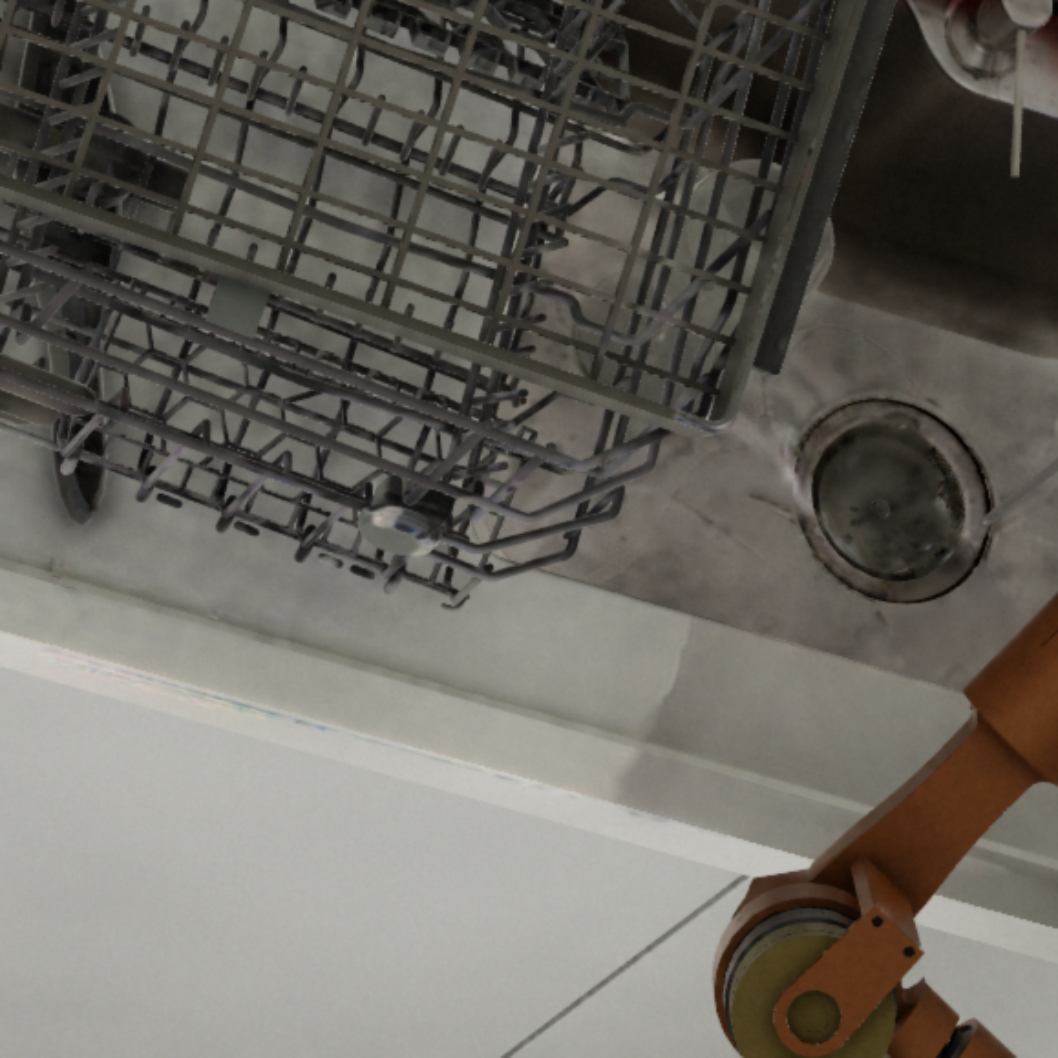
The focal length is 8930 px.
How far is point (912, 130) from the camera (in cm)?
476.9
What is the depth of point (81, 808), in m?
4.692
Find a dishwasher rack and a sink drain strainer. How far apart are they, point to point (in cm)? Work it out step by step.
Dishwasher rack: at (399, 497), depth ≈ 422.4 cm
Sink drain strainer: at (834, 465), depth ≈ 484.8 cm
Offset in the image plane ≈ 18.4 cm
Depth offset = 484.8 - 422.4 = 62.4 cm
Total distance = √(offset in the image plane² + depth offset²) = √(18.4² + 62.4²) = 65.1 cm
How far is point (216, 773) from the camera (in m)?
4.622
